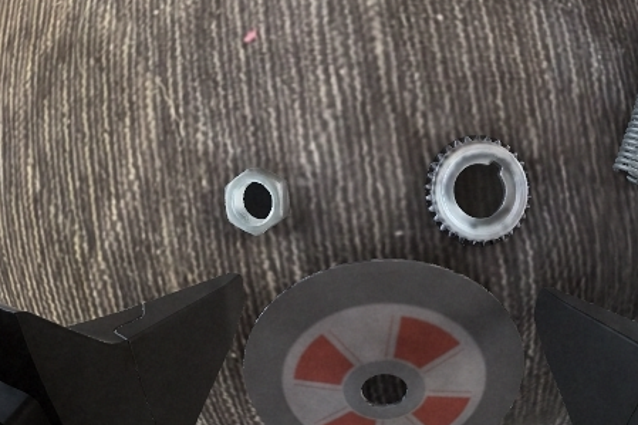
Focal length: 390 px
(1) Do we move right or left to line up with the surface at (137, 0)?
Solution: From what I can see, left.
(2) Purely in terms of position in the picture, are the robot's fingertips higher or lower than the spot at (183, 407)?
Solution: The robot's fingertips are higher in the picture.
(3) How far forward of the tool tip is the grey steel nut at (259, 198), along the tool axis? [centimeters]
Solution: 2.3 cm more.
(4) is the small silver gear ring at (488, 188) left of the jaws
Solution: No
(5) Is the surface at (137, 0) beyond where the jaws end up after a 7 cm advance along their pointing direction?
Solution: No
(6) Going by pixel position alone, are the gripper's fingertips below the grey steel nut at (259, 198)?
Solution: Yes.
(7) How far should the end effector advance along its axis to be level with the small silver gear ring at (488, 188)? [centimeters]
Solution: It's 1.8 cm.
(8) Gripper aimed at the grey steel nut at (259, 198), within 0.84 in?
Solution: No
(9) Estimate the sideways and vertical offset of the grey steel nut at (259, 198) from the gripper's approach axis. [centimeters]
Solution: It's 4.3 cm left and 2.4 cm up.
